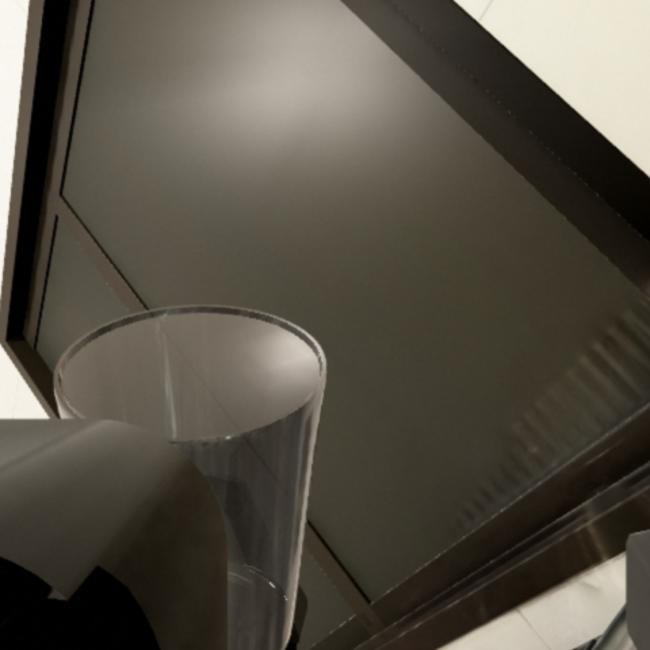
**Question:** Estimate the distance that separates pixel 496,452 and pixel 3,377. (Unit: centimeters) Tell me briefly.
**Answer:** roughly 126.2cm

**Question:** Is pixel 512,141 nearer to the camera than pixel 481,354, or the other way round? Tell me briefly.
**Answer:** It looks like pixel 512,141 is nearer.

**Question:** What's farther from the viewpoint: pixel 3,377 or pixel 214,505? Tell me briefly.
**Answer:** Pixel 3,377 is more distant.

